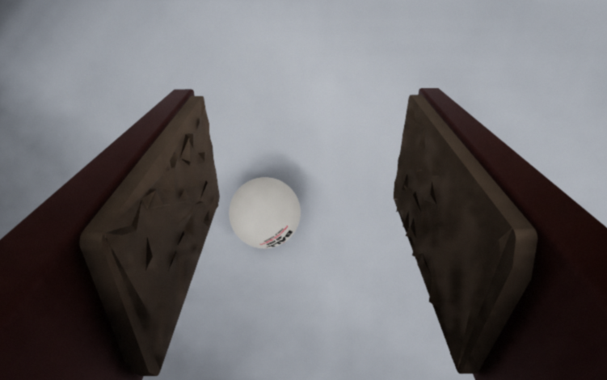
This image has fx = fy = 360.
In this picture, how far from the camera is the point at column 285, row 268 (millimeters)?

About 239 millimeters

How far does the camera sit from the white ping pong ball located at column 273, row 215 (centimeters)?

About 18.4 centimeters

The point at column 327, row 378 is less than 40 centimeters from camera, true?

Yes

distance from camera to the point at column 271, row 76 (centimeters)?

About 20.1 centimeters

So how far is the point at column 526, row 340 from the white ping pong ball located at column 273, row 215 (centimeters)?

About 15.5 centimeters

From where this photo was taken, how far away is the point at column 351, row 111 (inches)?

About 8.1 inches

